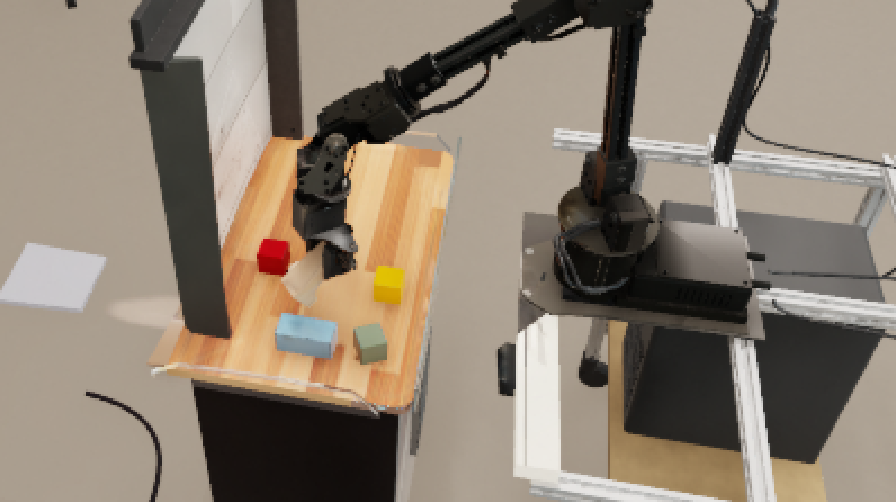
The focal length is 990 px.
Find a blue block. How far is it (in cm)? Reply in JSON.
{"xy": [309, 329], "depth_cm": 102.4}
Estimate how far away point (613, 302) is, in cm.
105.0
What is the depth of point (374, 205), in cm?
120.4
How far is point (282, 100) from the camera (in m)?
1.265
